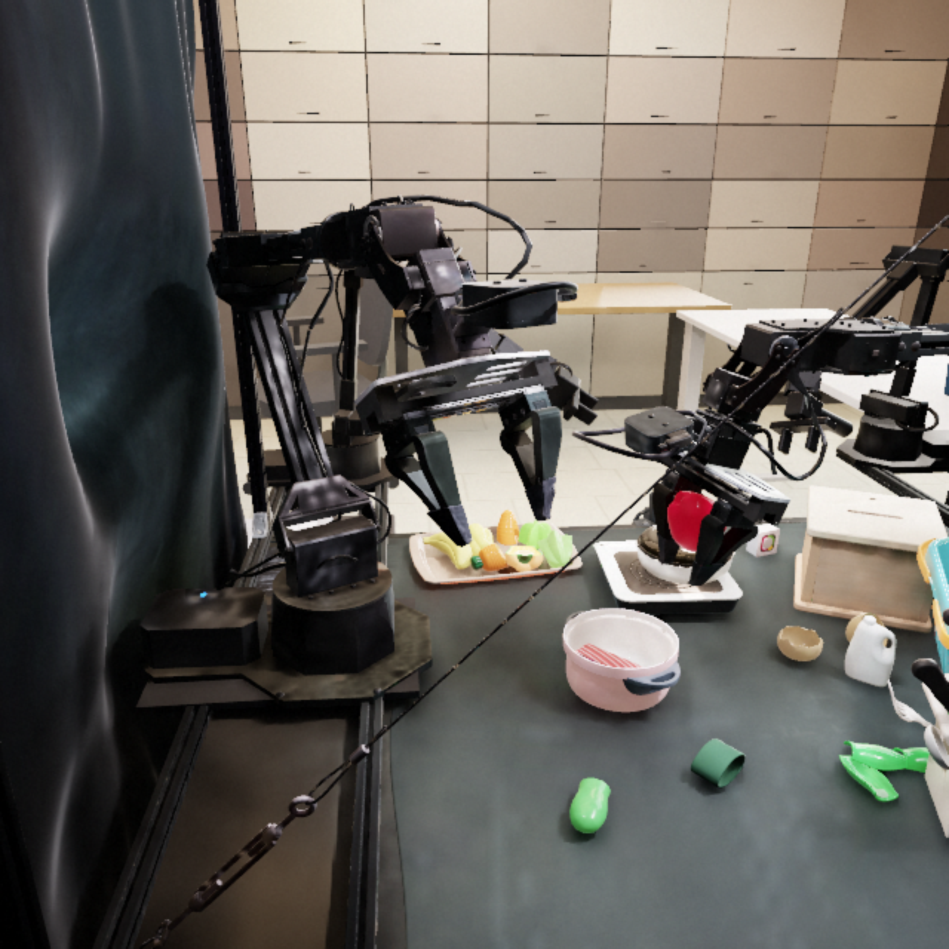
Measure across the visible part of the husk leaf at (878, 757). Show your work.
Actual size ≈ 4.6 cm
Edges: (852, 751), (905, 764)
Size in pixels = √((905 − 852)² + (764 − 751)²) = 55 px
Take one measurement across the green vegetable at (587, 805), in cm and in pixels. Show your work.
Actual size ≈ 2.8 cm
Edges: (572, 802), (607, 809)
Size in pixels = √((607 − 572)² + (809 − 802)²) = 36 px
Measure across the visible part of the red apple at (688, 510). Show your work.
Actual size ≈ 5.0 cm
Edges: (677, 542), (695, 492)
Size in pixels = √((695 − 677)² + (542 − 492)²) = 53 px
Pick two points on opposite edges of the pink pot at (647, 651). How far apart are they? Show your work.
Actual size ≈ 10.8 cm
Edges: (566, 659), (677, 659)
Size in pixels = 677 − 566 = 111 px
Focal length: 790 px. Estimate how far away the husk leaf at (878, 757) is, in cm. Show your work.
Depth = focal length × actual size / size in pixels = 790 × 4.6 / 55 = 66.1 cm
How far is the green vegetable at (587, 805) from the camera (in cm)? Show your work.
Depth = focal length × actual size / size in pixels = 790 × 2.8 / 36 = 61.4 cm
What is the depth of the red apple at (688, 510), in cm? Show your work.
Depth = focal length × actual size / size in pixels = 790 × 5.0 / 53 = 74.5 cm
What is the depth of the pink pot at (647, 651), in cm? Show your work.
Depth = focal length × actual size / size in pixels = 790 × 10.8 / 111 = 76.9 cm
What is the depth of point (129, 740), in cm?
83.0
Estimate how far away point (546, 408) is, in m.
0.562
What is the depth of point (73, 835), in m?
0.607
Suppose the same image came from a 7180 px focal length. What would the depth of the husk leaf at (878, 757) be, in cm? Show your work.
Depth = focal length × actual size / size in pixels = 7180 × 4.6 / 55 = 600.5 cm
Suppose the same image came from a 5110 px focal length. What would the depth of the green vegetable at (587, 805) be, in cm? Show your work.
Depth = focal length × actual size / size in pixels = 5110 × 2.8 / 36 = 397.4 cm
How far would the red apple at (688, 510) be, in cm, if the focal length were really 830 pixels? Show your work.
Depth = focal length × actual size / size in pixels = 830 × 5.0 / 53 = 78.3 cm
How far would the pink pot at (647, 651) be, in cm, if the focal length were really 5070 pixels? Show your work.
Depth = focal length × actual size / size in pixels = 5070 × 10.8 / 111 = 493.3 cm
